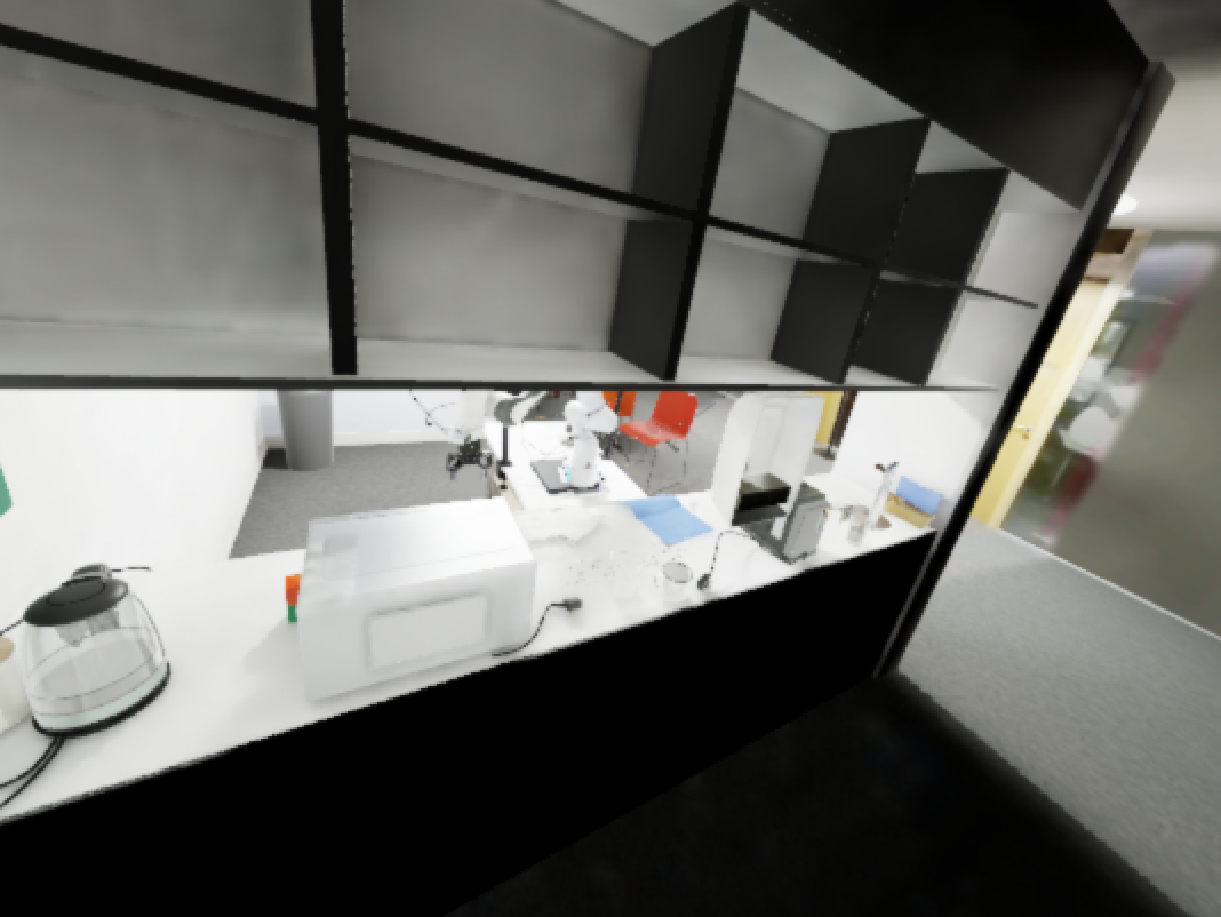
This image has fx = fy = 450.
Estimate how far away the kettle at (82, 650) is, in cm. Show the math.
Physical size ~ 23.8 cm
Edges: (50, 592), (118, 712)
Size in pixels = sqrt((118 - 50)**2 + (712 - 592)**2) = 138 px
Distance = focal length * physical size / size in pixels = 450 * 23.8 / 138 = 77.6 cm
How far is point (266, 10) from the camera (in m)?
0.70
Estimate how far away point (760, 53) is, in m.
0.91
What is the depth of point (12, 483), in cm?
95.3
